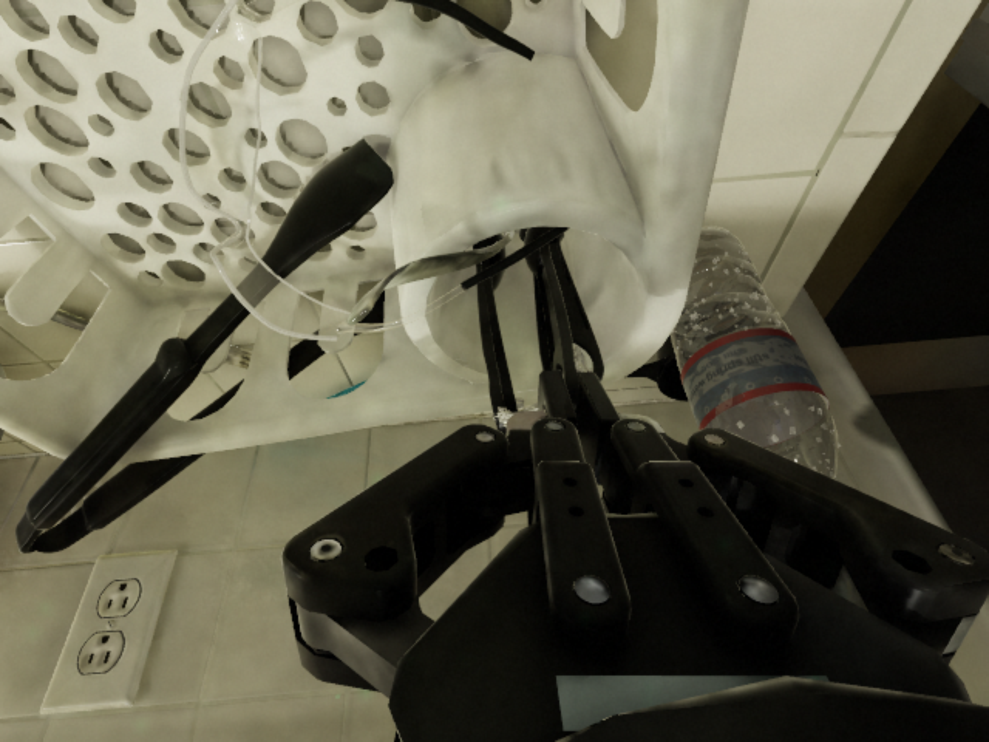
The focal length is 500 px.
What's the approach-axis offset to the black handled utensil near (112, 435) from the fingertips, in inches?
Something like 2.8 in.
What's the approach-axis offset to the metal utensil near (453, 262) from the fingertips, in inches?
Something like 0.8 in.
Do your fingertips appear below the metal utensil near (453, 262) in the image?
Yes.
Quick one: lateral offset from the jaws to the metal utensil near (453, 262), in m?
Estimate: 0.039 m left.
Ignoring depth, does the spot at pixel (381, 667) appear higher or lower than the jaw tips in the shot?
In the shot, the spot at pixel (381, 667) appears lower than the jaw tips.
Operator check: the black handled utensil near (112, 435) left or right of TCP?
Hmm, left.
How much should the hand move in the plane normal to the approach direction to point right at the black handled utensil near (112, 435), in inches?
Move 8.7 in left and 2.2 in down.
